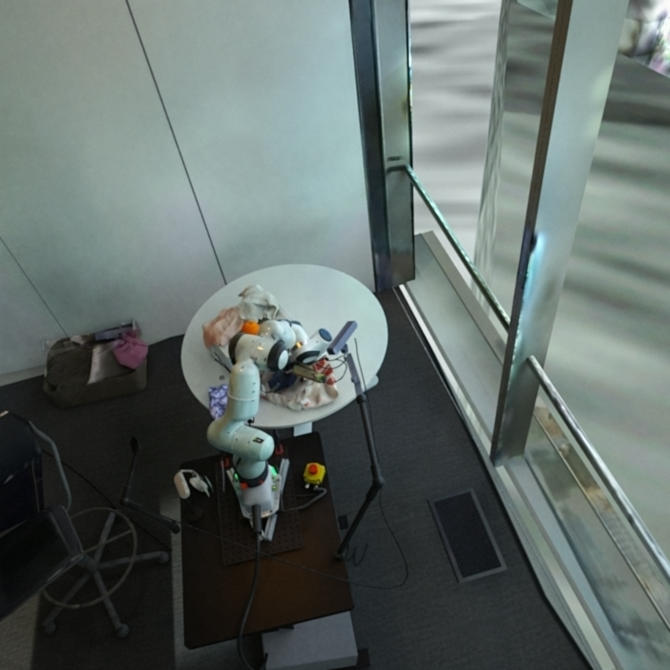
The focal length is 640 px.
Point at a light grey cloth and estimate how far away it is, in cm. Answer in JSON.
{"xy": [258, 300], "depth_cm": 293.8}
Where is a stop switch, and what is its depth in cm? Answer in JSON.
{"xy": [314, 470], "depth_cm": 253.0}
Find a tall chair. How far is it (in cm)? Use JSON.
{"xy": [30, 559], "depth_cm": 260.1}
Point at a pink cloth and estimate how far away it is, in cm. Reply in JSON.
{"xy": [229, 325], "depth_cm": 291.2}
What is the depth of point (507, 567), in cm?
301.6
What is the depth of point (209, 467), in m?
2.69
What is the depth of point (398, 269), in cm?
413.7
